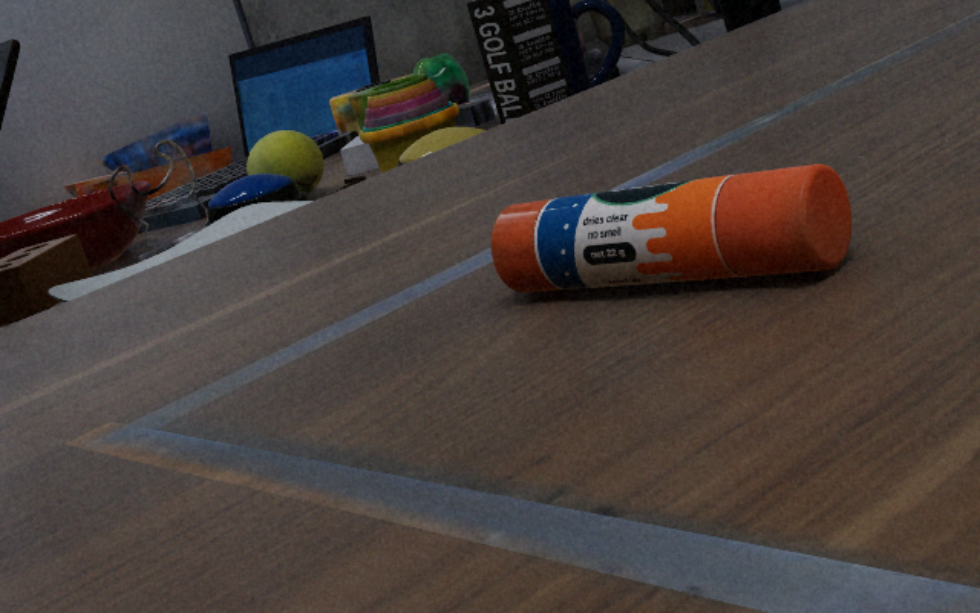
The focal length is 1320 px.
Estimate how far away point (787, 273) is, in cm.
34.9
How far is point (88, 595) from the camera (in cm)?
27.5
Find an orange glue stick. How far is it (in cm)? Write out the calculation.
Position in the image: (591, 229)
Edges: (609, 191), (620, 284)
Size in pixels = sqrt((620 - 609)^2 + (284 - 191)^2) = 94 px
Real size: about 2.7 cm
Depth = focal length * real size / size in pixels = 1320 * 2.7 / 94 = 37.9 cm
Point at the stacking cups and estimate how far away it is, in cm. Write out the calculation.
Position in the image: (391, 100)
Edges: (367, 107), (436, 85)
Size in pixels = sqrt((436 - 367)^2 + (107 - 85)^2) = 72 px
Real size: about 5.9 cm
Depth = focal length * real size / size in pixels = 1320 * 5.9 / 72 = 108.2 cm
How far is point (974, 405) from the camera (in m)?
0.239
